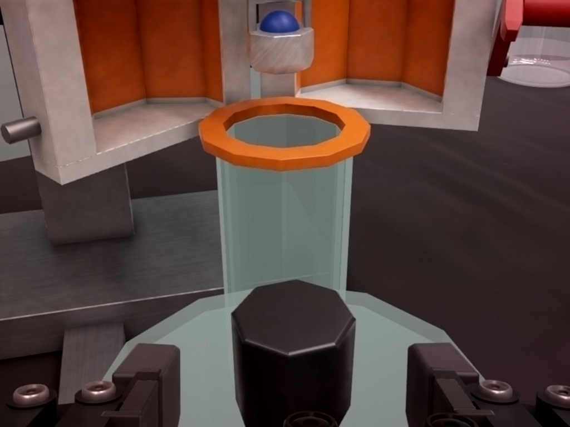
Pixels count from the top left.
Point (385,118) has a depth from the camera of 244 millimetres.
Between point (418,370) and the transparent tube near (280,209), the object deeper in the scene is the transparent tube near (280,209).
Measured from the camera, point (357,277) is 323 millimetres away.
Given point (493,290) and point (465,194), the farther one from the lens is point (465,194).
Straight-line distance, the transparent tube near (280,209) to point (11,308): 136 millimetres.
